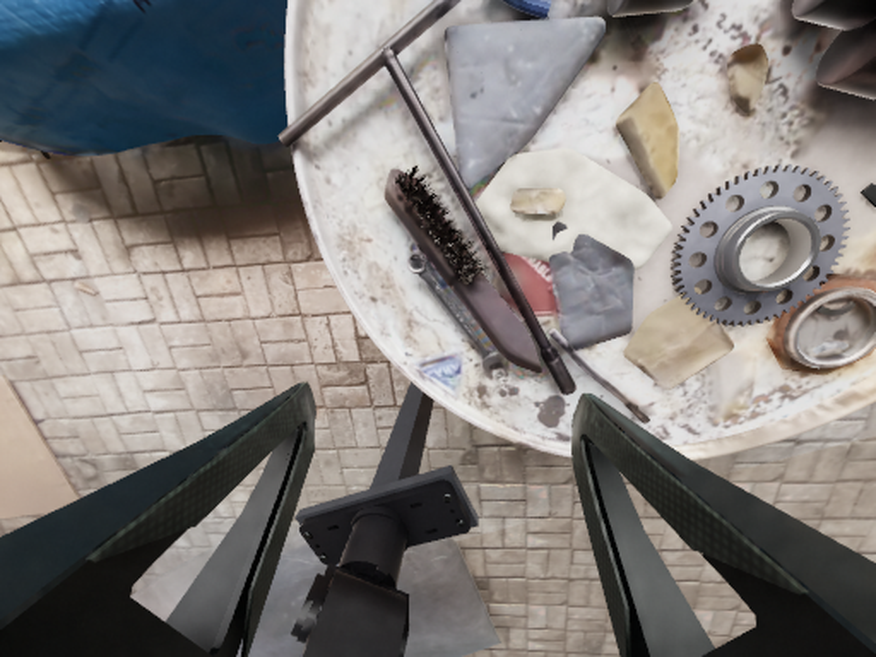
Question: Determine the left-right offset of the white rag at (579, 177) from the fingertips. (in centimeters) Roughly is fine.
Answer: right 10 cm

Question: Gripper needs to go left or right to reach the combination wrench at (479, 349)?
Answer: right

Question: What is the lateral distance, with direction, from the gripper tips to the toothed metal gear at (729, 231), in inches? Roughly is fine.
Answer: right 8 in

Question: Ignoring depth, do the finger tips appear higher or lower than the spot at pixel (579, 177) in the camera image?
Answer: lower

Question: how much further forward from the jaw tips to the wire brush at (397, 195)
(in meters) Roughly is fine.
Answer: approx. 0.19 m

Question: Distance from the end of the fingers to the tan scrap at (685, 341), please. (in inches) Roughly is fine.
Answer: approx. 10 in

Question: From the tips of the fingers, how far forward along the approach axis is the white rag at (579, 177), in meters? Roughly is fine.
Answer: approx. 0.19 m

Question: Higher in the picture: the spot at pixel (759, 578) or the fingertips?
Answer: the fingertips

